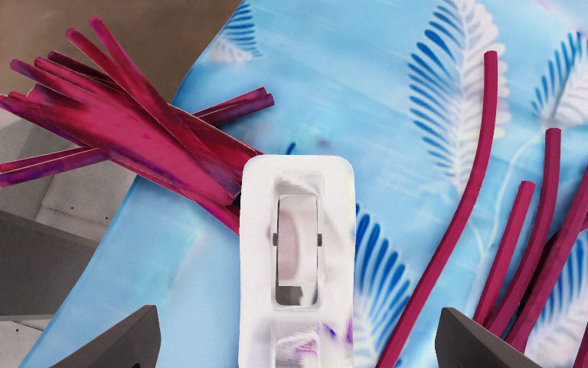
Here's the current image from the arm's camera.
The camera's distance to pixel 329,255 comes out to 17.4 centimeters.
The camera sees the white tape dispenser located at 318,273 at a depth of 20.3 centimeters.
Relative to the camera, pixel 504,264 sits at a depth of 20.3 centimeters.
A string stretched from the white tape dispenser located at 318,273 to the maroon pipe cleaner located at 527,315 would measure 9.9 centimeters.
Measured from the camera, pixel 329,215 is 17.3 centimeters away.
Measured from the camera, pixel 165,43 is 109.5 centimeters away.
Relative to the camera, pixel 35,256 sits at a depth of 50.3 centimeters.
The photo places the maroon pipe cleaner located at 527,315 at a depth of 18.8 centimeters.
